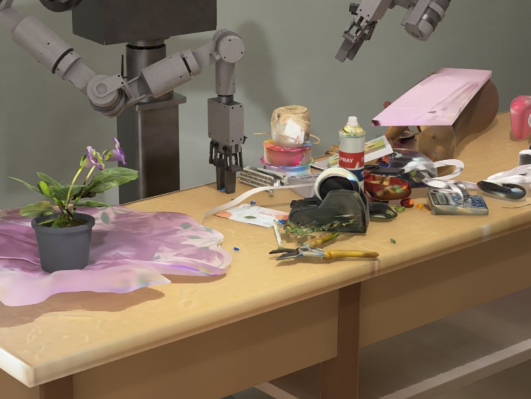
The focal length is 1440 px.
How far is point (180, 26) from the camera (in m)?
3.538
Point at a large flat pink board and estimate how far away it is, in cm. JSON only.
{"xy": [430, 107], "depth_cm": 349.0}
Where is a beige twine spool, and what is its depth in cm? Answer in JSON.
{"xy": [292, 128], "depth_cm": 344.2}
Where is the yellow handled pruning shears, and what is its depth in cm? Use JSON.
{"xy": [309, 245], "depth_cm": 300.3}
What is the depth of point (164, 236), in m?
3.085
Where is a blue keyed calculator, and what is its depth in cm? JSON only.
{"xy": [471, 206], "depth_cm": 325.6}
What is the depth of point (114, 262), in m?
2.862
